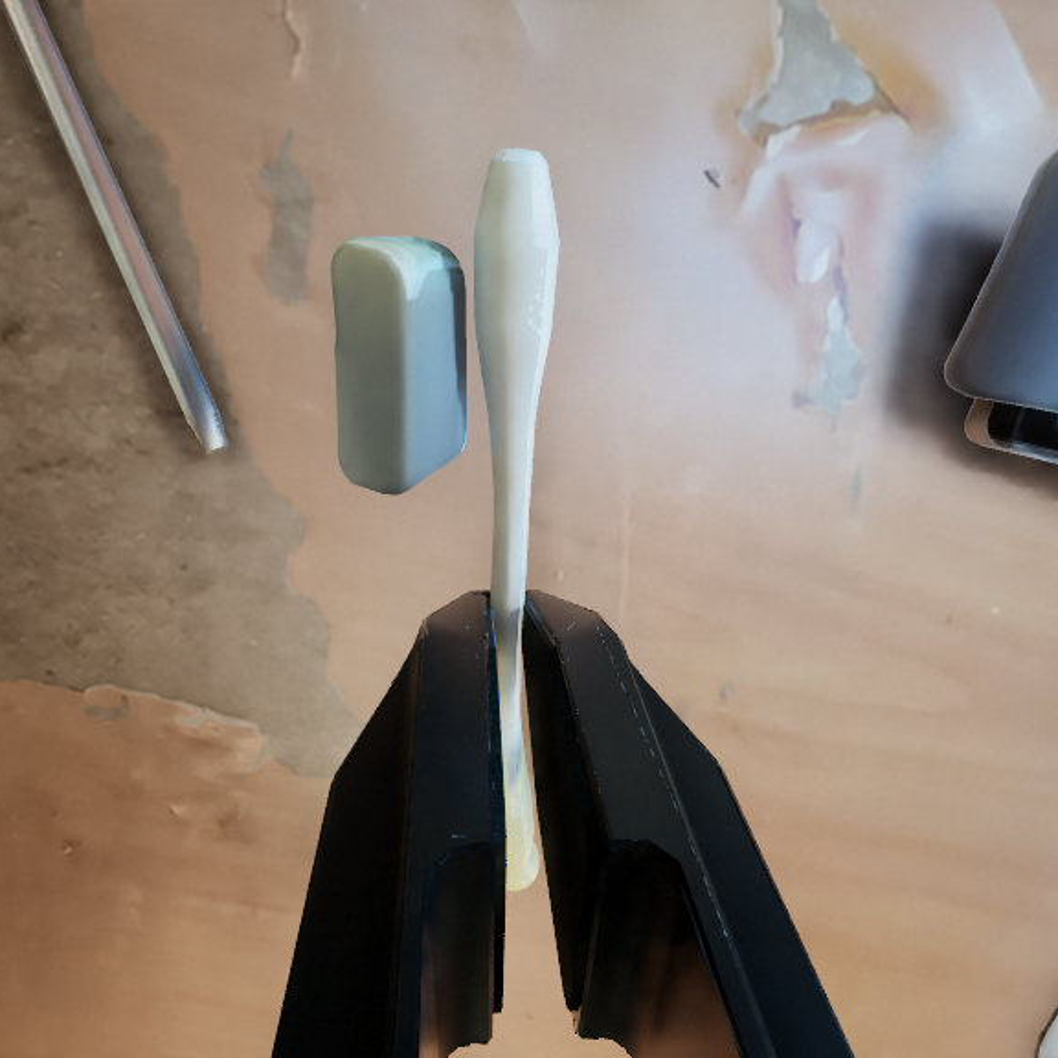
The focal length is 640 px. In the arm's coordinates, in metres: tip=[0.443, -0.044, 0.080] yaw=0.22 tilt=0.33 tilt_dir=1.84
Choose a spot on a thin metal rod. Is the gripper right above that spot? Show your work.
Thin metal rod: pixel (112, 219)
Going straight down, the gripper lands at: (493, 540)
Error right in the picture ≈ -0.080 m
Error up in the picture ≈ 0.071 m
Picture right, in the arm's axes = (cos(yaw), sin(yaw)) = (cos(0.22), sin(0.22)) = (0.976, 0.218)
Picture up, in the arm's axes = (-sin(yaw), cos(yaw)) = (-0.218, 0.976)
Move = error right · picture right + error up · picture up = -0.080 · (0.976, 0.218) + 0.071 · (-0.218, 0.976) = (-0.094, 0.052) m
Goal = tip + move = (0.443, -0.044) + (-0.094, 0.052) = (0.349, 0.008) m
Distance to move = √((-0.094)² + 0.052²) = 0.107 m
Lined up (within 0.02 m)? 0.107 ≥ 0.02, so no
